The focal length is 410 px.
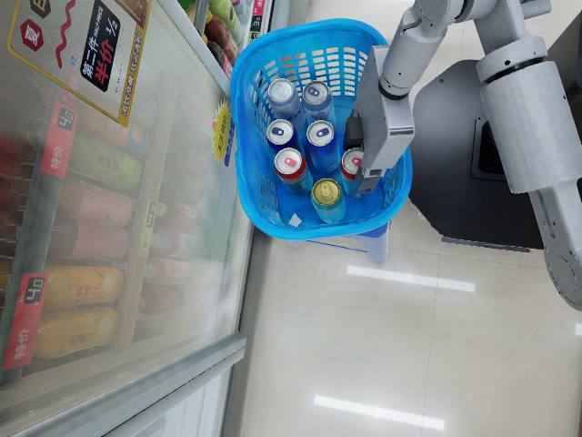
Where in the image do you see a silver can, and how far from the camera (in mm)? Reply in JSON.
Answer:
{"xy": [292, 110], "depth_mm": 907}

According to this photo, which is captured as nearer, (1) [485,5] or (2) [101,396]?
(1) [485,5]

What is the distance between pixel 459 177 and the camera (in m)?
1.148

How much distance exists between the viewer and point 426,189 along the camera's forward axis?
45.56 inches

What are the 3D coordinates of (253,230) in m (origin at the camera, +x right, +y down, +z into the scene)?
(-0.102, 0.033, 1.114)

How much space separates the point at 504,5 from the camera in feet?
1.360

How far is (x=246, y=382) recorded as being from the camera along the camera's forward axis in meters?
1.261

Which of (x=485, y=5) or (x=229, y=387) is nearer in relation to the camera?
(x=485, y=5)

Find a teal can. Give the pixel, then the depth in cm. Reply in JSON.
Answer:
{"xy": [333, 193], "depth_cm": 80.9}

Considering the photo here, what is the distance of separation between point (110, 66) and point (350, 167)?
0.486 metres

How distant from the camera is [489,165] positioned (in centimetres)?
106.3

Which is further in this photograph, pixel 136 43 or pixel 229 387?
pixel 229 387

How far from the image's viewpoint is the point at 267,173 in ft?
3.001

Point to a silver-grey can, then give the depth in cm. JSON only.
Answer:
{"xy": [321, 104], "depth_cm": 85.3}

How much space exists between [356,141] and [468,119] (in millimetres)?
626

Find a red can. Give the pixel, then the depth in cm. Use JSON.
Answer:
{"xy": [296, 185], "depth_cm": 89.2}

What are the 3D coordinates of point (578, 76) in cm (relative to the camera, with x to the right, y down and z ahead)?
(44.1, -21.8, 63.4)

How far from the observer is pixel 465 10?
0.430 meters

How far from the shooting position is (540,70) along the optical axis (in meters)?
0.402

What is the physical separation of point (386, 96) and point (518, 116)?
0.203 meters

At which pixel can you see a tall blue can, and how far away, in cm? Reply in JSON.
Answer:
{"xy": [328, 145], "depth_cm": 83.6}

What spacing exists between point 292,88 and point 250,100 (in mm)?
95
